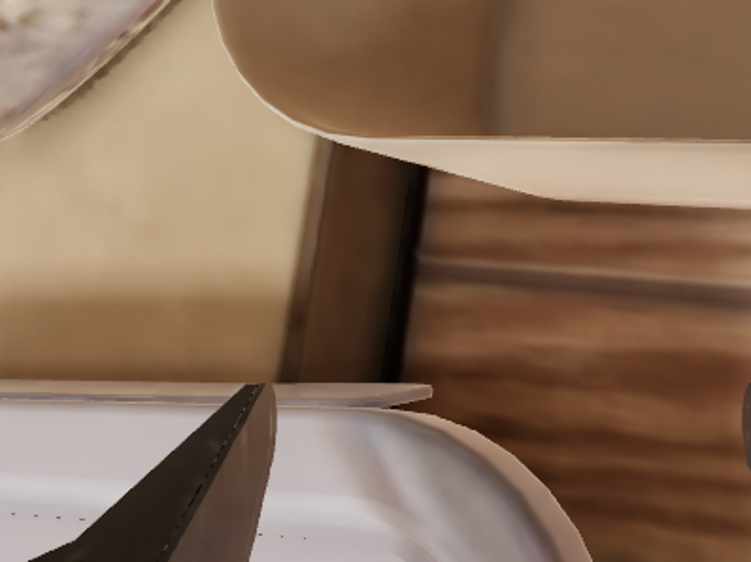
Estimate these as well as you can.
Distance from the fingertips to the point at (668, 468): 14.8 cm.
The estimated depth of the point at (595, 385) from the camera is 24.1 cm.
To center the point at (36, 425) on the tool axis, the gripper moves 9.7 cm to the left and 6.9 cm down.
From the hand's current position, the point at (595, 385) is to the right.
In the gripper's forward direction, the gap from the tips to the point at (36, 425) measures 9.1 cm.
